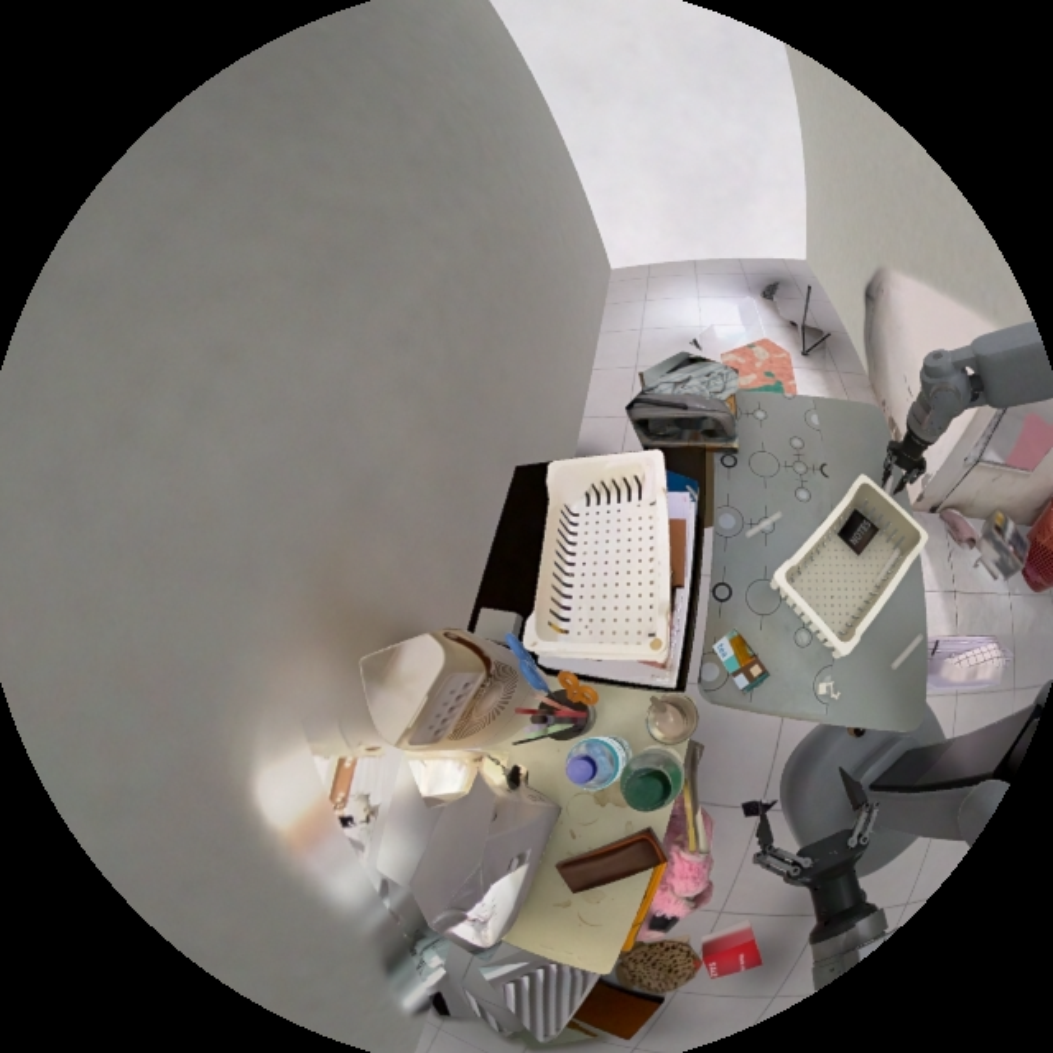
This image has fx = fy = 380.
Query: distance from camera to the white plastic slotted basket at [864, 494] (cm)? Tell me briefly.
Result: The depth is 51.7 cm.
Query: Can the hand, opened 10 cm, get around the white basket at [598, 601]? Yes or no?
Result: No.
Query: Distance of the white basket at [598, 601] from the lens (cm)? Tell me briefly.
Result: 55.1 cm from the camera.
